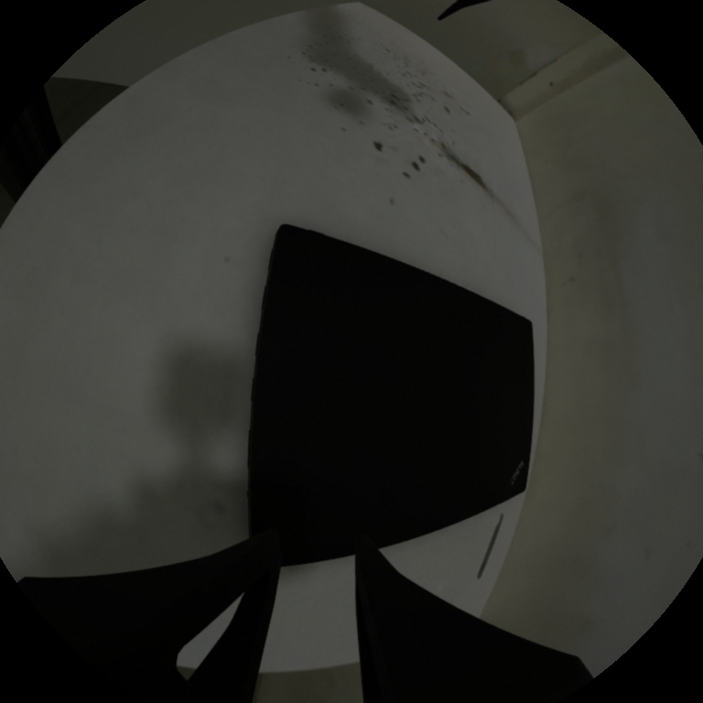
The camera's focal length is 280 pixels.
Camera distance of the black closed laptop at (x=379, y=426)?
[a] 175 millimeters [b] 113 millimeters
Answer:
a
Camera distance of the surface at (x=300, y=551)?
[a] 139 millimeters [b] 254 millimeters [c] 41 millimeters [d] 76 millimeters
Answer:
a
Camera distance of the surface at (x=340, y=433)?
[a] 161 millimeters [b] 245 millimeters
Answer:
a
